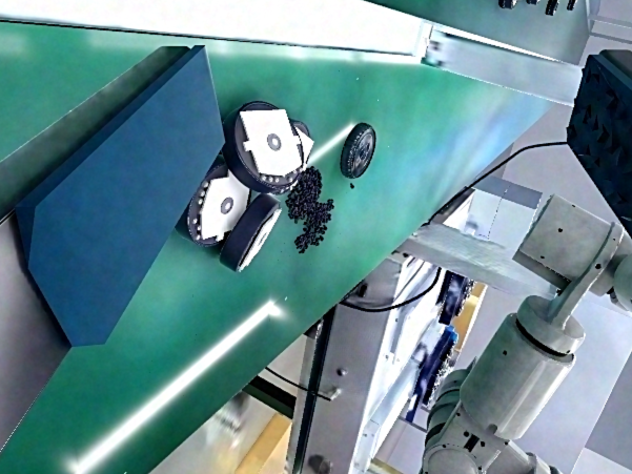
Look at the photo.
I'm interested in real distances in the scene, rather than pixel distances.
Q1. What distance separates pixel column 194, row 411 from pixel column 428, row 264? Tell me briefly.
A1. Estimated: 730 millimetres.

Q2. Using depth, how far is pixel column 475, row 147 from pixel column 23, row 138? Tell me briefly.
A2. ~997 millimetres

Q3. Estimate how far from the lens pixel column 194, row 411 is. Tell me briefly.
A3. Maybe 383 millimetres.

